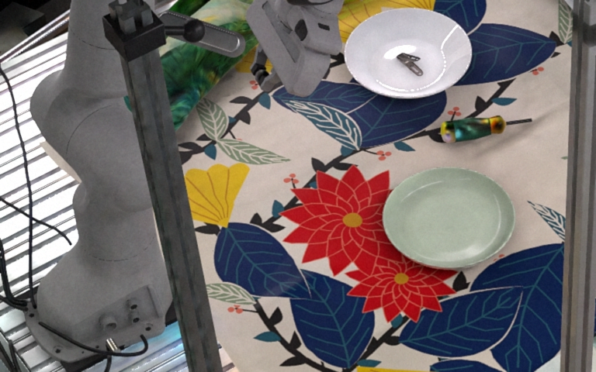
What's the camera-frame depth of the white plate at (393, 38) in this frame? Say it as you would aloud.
Three hundred fifty-one centimetres

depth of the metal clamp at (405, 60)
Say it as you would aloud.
Three hundred forty-six centimetres

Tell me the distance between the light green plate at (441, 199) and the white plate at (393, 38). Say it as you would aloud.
Thirty-five centimetres

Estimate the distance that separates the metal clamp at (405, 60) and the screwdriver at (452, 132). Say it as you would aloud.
Eighteen centimetres

